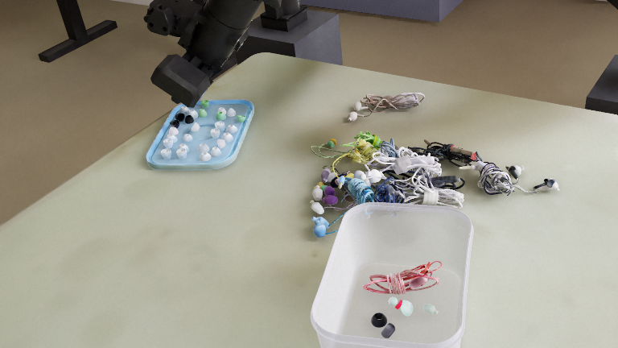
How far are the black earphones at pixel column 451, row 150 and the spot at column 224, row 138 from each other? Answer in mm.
290 millimetres

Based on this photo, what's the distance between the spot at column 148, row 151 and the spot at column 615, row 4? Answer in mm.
614 millimetres or so.

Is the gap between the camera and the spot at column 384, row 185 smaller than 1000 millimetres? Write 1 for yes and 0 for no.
1

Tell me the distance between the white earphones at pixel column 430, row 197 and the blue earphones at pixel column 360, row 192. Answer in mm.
It comes to 80 millimetres.

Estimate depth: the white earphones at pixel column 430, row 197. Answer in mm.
Estimated at 708 millimetres.

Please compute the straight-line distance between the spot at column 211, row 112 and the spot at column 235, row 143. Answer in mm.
Close to 101 millimetres.

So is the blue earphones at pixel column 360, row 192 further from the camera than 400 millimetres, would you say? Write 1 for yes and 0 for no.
1

